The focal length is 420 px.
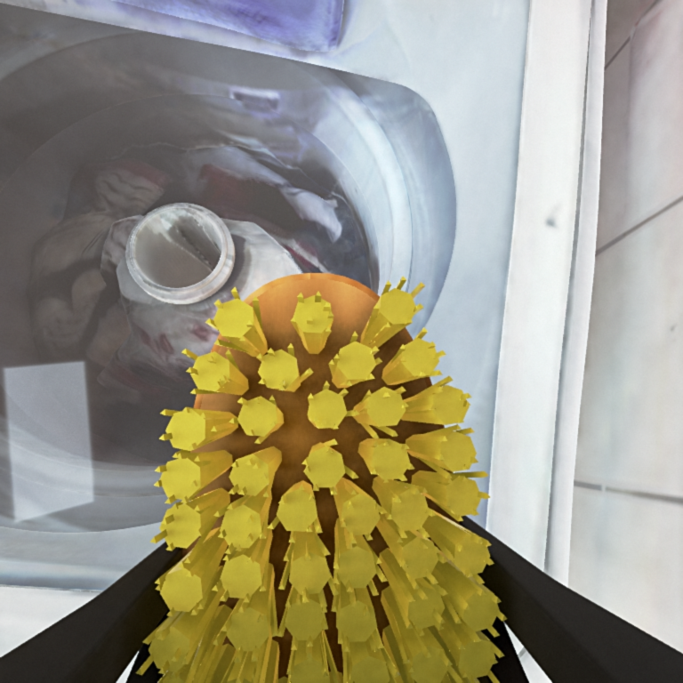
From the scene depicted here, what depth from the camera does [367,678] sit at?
0.230 feet

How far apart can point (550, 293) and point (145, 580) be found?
0.824ft

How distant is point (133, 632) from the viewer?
6.9 cm

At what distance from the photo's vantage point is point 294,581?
7.0 cm

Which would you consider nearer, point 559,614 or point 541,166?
point 559,614

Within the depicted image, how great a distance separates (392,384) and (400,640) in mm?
48

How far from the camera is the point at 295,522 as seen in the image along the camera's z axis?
71mm

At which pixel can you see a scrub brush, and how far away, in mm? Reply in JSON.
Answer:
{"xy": [269, 539], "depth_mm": 85}

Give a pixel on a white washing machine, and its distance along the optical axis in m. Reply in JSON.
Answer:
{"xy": [582, 243], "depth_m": 0.257}

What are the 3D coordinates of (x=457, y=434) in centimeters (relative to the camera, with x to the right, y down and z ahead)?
(2.1, 1.7, 7.4)

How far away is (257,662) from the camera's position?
72 millimetres

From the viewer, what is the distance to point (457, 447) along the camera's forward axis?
7.4 cm

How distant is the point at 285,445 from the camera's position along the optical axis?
0.302 ft

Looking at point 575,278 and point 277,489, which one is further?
point 575,278

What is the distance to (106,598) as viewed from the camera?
0.070 metres

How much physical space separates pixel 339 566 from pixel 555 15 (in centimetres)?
35.5

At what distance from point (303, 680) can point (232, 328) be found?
0.060m

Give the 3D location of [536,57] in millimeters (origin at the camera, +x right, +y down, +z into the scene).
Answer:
(127, -185, 273)

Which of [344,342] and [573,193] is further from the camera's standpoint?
[573,193]
